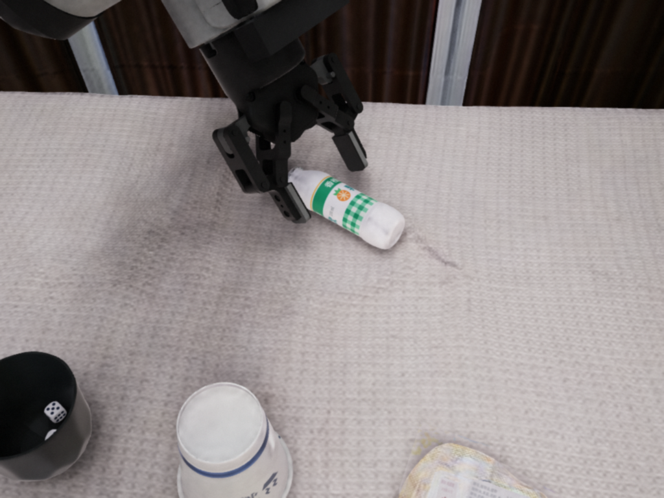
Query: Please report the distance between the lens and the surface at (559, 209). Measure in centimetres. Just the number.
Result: 61.7
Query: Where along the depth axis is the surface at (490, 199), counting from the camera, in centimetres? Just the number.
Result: 62.5
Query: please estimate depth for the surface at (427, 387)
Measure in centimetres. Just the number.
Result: 49.7
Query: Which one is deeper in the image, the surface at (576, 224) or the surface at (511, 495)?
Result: surface at (576, 224)
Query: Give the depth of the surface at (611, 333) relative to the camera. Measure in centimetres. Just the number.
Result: 52.9
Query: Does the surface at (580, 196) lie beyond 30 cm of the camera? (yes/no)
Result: Yes
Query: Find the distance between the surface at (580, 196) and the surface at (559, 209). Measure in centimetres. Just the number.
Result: 3.0
